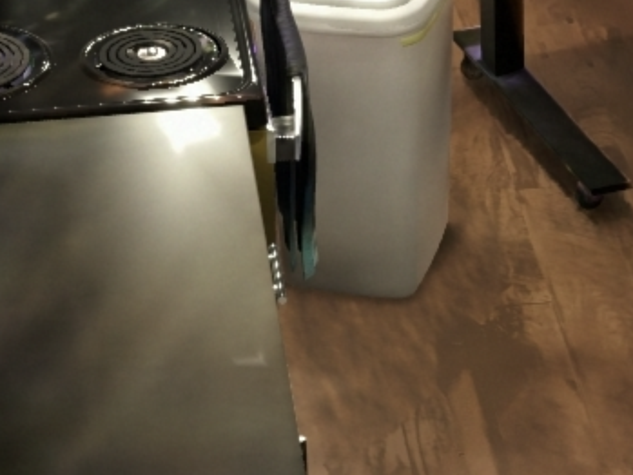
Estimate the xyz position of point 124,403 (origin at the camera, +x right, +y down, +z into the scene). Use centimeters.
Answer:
(-21.3, 18.4, 346.4)

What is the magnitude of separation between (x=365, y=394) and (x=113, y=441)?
175.6 cm

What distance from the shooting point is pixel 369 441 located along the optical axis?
5.010 meters

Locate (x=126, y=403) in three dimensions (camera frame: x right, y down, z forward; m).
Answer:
(-0.211, 0.184, 3.464)

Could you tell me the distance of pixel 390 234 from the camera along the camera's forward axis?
208.63 inches

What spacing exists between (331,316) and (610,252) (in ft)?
1.730

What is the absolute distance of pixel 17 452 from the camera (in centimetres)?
338.9

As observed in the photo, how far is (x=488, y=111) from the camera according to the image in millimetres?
5968

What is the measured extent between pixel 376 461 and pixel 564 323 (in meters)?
0.513

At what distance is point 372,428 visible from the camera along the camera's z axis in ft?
16.538

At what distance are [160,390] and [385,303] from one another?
1.913 metres

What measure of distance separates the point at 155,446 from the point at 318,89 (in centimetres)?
184.8

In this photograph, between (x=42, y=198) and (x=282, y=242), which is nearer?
(x=42, y=198)

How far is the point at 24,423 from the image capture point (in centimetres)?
343.8

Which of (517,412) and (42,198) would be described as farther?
(517,412)

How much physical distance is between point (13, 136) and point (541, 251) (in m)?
1.694

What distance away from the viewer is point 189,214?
12.544 ft

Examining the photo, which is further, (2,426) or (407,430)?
(407,430)

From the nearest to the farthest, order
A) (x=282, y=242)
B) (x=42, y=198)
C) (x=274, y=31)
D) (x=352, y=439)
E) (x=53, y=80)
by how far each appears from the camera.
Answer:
1. (x=42, y=198)
2. (x=53, y=80)
3. (x=274, y=31)
4. (x=352, y=439)
5. (x=282, y=242)

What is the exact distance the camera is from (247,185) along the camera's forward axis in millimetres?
3881

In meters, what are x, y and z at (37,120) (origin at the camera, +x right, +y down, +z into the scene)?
(-0.364, -0.152, 4.058)

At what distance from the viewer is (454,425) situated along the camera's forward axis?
16.538ft

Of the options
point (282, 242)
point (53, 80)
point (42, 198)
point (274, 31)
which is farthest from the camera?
point (282, 242)
